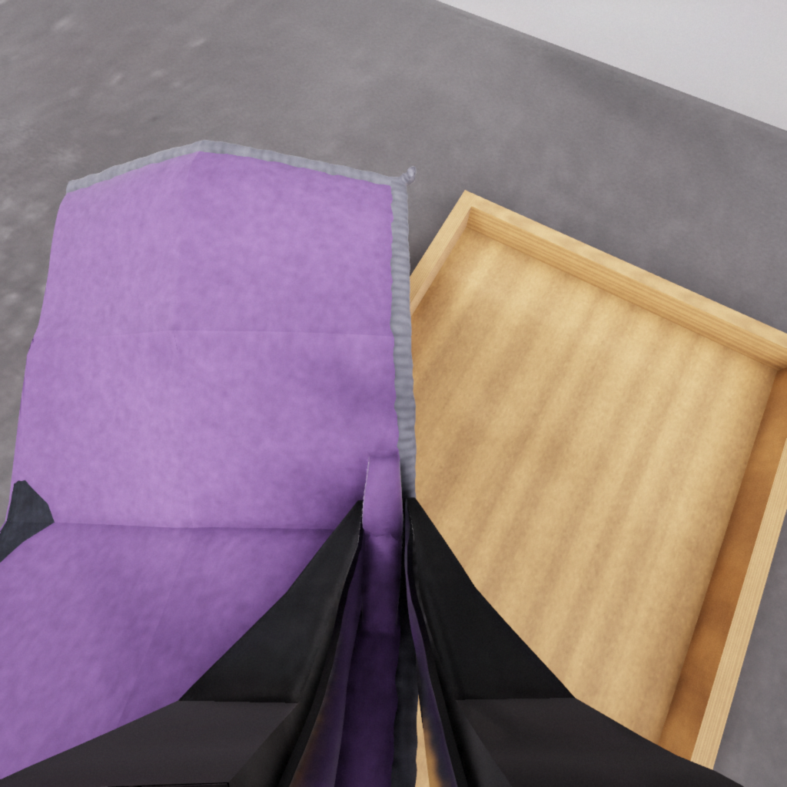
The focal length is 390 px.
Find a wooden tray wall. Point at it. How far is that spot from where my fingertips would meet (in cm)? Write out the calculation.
Where the fingertips would meet: at (383, 517), depth ≈ 10.9 cm
Wooden tray wall: at (754, 342), depth ≈ 19.7 cm
Forward = object depth − fingertip depth = 19.7 − 10.9 = 8.8 cm
Right of the fingertips ≈ 18.6 cm
Down from the fingertips ≈ -6.1 cm
Distance = √(forward² + right² + down²) = √(8.8² + 18.6² + (-6.1)²) = 21.5 cm
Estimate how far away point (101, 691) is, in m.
0.09
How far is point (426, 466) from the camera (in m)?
0.19
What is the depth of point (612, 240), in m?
0.24
